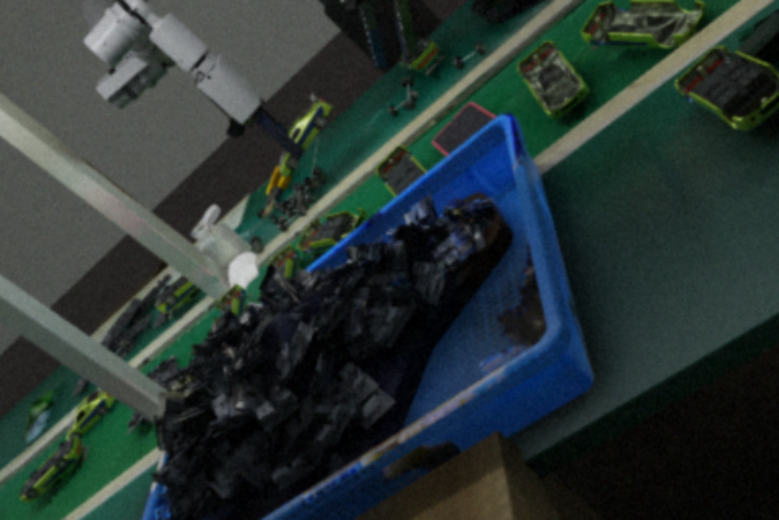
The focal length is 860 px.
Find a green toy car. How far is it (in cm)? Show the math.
Position in the image: (315, 119)
Edge pixels: (296, 142), (324, 101)
Apparent size = sqrt((324 - 296)**2 + (142 - 101)**2) = 50 px
Physical size ~ 8.0 cm
Distance from the camera = focal length * physical size / apparent size = 860 * 8.0 / 50 = 137.6 cm
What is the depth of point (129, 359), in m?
1.66
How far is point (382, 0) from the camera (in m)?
1.72
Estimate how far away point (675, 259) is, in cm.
70.3
